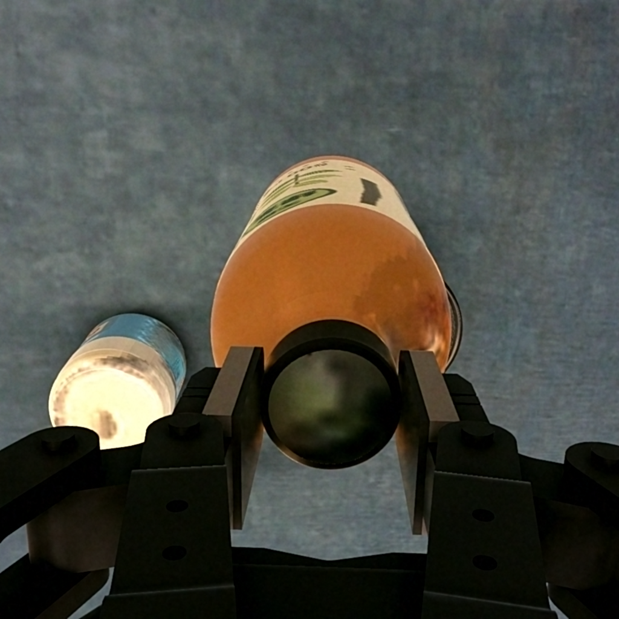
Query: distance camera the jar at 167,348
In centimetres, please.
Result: Looks like 50.4 cm.
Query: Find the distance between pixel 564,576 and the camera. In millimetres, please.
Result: It's roughly 110 mm from the lens.
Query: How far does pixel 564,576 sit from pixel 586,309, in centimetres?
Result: It comes to 45.3 cm.
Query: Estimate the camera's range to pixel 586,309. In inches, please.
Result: It's 20.9 in away.
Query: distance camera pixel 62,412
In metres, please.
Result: About 0.464 m.
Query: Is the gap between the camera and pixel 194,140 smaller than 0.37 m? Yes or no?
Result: No
